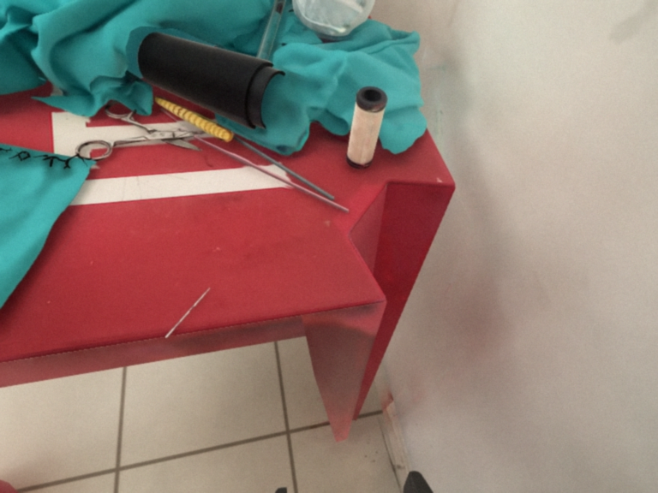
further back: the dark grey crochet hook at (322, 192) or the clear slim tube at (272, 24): the clear slim tube
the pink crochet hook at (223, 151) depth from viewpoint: 10.8 in
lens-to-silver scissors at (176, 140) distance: 11.0 in
